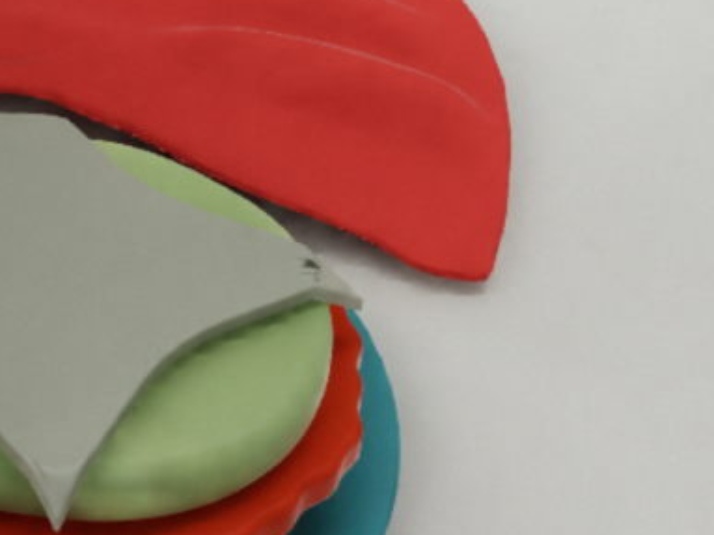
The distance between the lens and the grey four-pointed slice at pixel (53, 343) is 24.2 cm.
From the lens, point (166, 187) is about 27.5 cm away.
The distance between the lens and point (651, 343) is 30.5 cm.
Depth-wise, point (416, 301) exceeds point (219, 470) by 6.9 cm.
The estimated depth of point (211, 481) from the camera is 23.8 cm.
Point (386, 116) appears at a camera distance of 32.0 cm.
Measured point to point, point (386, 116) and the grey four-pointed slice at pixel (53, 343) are 9.3 cm apart.
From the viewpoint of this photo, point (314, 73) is 32.0 cm away.
